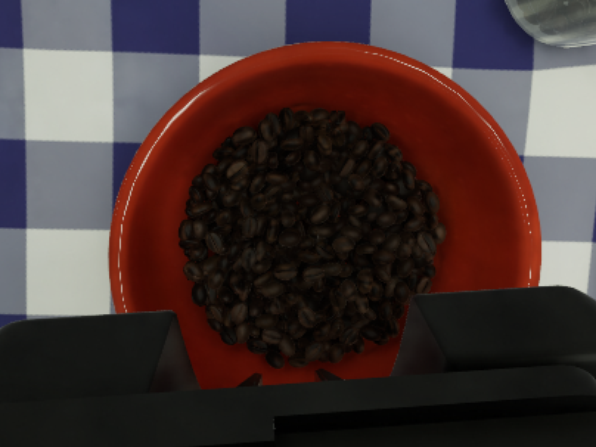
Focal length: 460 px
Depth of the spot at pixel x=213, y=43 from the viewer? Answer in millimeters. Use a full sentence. The spot at pixel x=213, y=43 sits 208 millimeters from the camera.
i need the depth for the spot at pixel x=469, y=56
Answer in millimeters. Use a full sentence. The spot at pixel x=469, y=56 is at a depth of 216 millimeters.
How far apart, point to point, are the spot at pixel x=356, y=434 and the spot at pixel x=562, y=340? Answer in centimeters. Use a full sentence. The distance from the spot at pixel x=356, y=434 to the spot at pixel x=562, y=340 is 2.2 centimeters.
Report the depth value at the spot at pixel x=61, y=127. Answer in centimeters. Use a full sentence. In this image, the depth of the spot at pixel x=61, y=127 is roughly 21.1 centimeters.
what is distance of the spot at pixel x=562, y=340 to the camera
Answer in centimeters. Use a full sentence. The spot at pixel x=562, y=340 lies at roughly 4.5 centimeters from the camera.
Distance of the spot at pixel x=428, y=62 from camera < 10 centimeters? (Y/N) N
